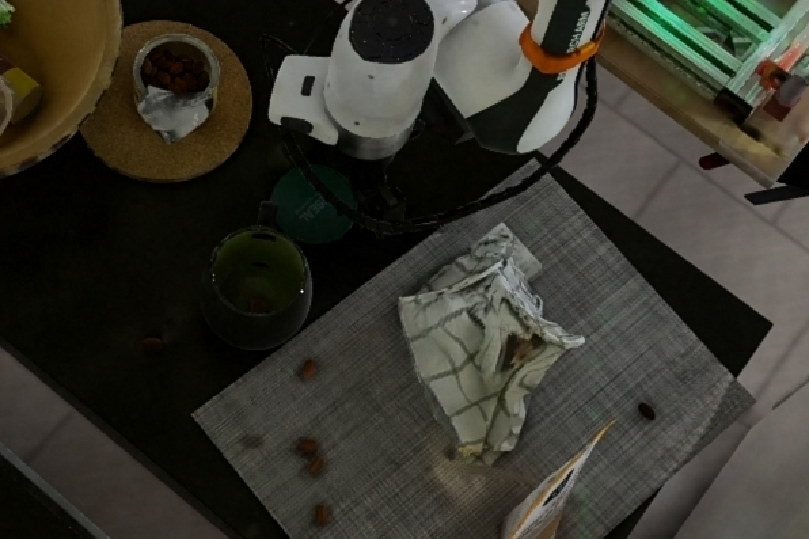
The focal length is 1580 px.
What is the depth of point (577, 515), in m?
1.483
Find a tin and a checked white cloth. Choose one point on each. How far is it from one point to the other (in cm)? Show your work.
Tin: pixel (186, 78), depth ≈ 158.6 cm
Checked white cloth: pixel (451, 327), depth ≈ 148.8 cm
Offset in the image plane ≈ 35.5 cm
Depth offset = 158.6 - 148.8 = 9.8 cm
Total distance = √(offset in the image plane² + depth offset²) = √(35.5² + 9.8²) = 36.8 cm
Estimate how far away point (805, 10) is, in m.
1.729
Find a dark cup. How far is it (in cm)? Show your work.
Pixel: (224, 285)
Edge pixels: (214, 331), (299, 247)
Size in the image = √((299 - 214)² + (331 - 247)²) = 120 px
Actual size ≈ 11.3 cm
Distance from the camera = focal length · actual size / size in the image = 1580 · 11.3 / 120 = 148.8 cm
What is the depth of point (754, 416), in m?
2.338
